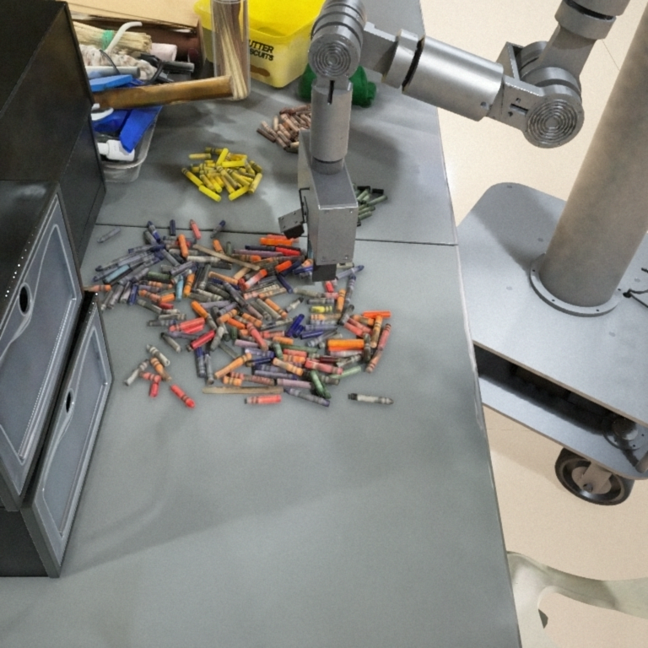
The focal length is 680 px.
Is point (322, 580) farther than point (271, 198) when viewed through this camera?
No

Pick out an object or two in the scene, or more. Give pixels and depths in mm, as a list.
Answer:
- brown cylinder (147, 94): 1043 mm

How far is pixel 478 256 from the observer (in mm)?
1469

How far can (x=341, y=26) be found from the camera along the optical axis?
0.66 m

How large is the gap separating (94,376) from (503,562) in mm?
467

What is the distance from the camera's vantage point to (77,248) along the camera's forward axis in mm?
906

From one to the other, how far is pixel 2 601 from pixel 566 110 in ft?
2.43

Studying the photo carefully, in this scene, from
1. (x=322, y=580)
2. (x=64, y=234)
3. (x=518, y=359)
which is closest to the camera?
(x=64, y=234)

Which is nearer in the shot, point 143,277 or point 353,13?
point 353,13

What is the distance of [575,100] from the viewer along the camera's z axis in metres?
0.71

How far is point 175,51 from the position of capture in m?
1.22

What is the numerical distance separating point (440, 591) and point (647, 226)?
0.87 m

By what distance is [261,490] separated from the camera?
715mm

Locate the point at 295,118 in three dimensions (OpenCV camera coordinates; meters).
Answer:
(-0.049, -0.356, 1.171)

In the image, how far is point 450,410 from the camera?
2.618 ft

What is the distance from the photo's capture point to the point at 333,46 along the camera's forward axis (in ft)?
2.16

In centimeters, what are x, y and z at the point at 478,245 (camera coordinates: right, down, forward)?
(34.2, -17.4, 149.5)

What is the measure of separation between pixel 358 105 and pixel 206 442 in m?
0.75
